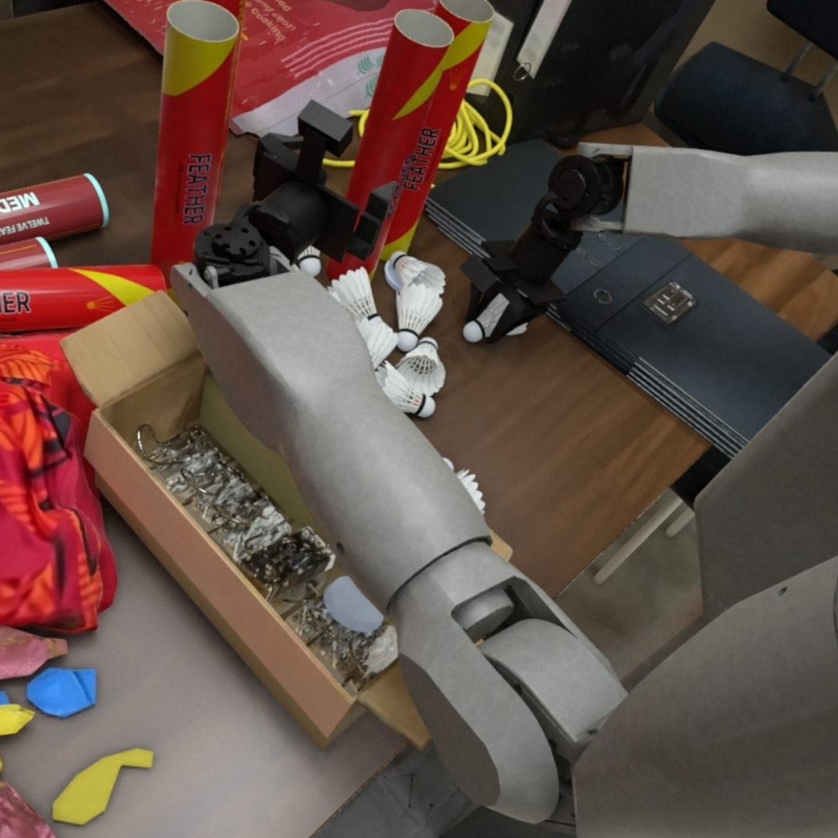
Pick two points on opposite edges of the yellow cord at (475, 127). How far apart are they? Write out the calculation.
Real span ≈ 7.8 cm
Edge pixels: (457, 121), (506, 139)
Span in pixels = √((506 - 457)² + (139 - 121)²) = 52 px
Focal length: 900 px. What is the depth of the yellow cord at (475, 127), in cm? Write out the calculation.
Distance = focal length · real span / span in pixels = 900 · 7.8 / 52 = 135.0 cm
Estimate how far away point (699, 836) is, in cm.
44.0
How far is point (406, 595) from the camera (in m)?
0.60
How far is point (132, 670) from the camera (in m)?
0.76
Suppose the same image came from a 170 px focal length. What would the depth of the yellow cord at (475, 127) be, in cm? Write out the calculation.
Distance = focal length · real span / span in pixels = 170 · 7.8 / 52 = 25.5 cm
